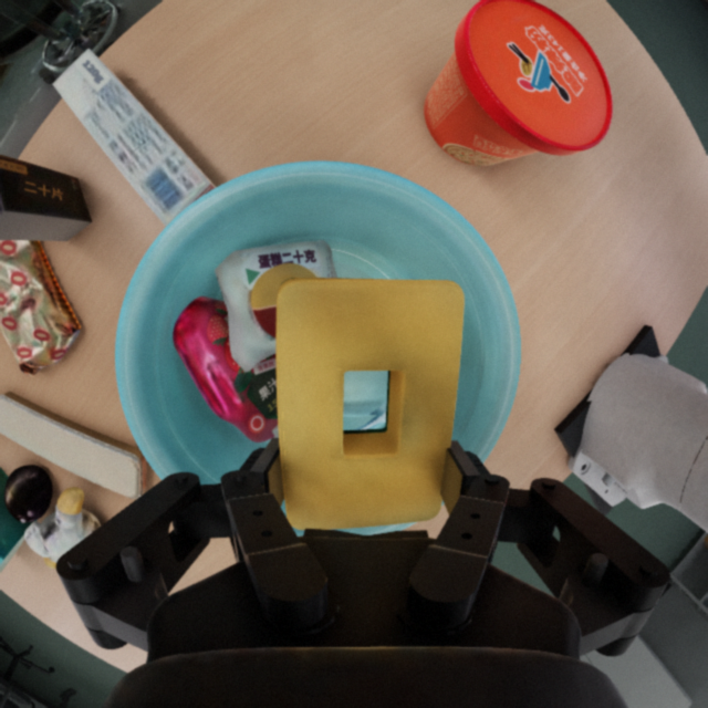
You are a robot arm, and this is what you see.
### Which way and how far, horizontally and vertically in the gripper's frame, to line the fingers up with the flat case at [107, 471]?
0.231 m to the left / 0.074 m down

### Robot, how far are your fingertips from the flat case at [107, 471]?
0.261 m

